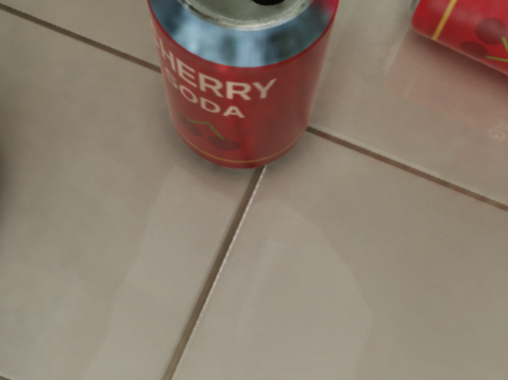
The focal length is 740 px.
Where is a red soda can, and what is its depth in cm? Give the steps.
Position in the image: (247, 42)
Endpoints: (155, 42), (337, 6)
Apparent size = √((337 − 155)² + (42 − 6)²) = 186 px
Real size ≈ 6.4 cm
Distance = focal length × real size ÷ apparent size = 740 × 6.4 ÷ 186 = 25.5 cm
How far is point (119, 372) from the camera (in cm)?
31.2
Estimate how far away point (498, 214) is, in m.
0.351
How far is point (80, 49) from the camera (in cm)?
35.2
